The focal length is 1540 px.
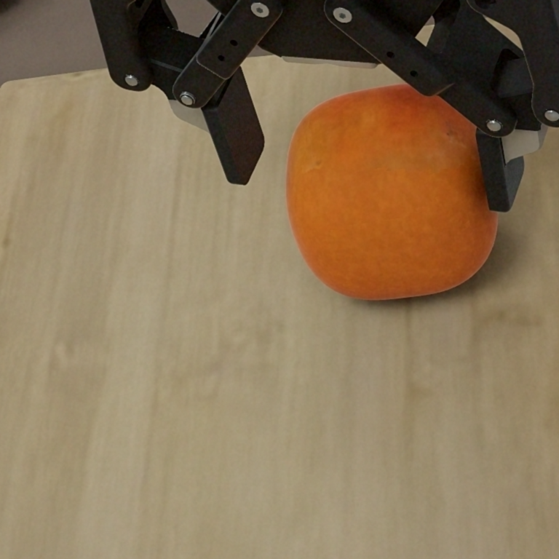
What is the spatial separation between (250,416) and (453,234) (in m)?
0.09

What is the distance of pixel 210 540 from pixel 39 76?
27.5 centimetres

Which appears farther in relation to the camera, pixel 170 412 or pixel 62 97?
pixel 62 97

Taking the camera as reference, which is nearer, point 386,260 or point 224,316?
point 386,260

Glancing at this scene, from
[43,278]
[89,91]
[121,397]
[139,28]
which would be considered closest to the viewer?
[139,28]

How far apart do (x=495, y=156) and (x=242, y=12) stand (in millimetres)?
89

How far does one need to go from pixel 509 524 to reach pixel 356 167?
12.0 cm

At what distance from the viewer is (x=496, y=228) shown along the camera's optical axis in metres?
0.51

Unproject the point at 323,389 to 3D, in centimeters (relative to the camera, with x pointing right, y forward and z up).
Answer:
(1.5, 51.9, -3.7)

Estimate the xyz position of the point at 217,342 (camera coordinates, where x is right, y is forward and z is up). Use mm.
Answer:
(-22, 542, -22)

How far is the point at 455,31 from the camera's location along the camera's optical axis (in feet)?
1.47

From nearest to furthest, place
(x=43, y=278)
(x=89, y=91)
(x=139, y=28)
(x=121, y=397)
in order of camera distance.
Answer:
(x=139, y=28), (x=121, y=397), (x=43, y=278), (x=89, y=91)

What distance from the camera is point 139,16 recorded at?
0.48m

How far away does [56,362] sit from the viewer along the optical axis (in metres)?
0.55

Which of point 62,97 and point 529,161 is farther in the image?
point 62,97

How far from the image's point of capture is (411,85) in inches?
17.53

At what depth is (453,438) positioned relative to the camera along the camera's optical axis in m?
0.50

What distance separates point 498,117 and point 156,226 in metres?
0.18

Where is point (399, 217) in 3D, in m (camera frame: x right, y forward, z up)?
(0.038, 0.488, 0.019)

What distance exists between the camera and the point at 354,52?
0.45 meters

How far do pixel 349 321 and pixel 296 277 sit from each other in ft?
0.10

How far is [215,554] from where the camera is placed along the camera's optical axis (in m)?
0.49

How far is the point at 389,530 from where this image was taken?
1.573 ft
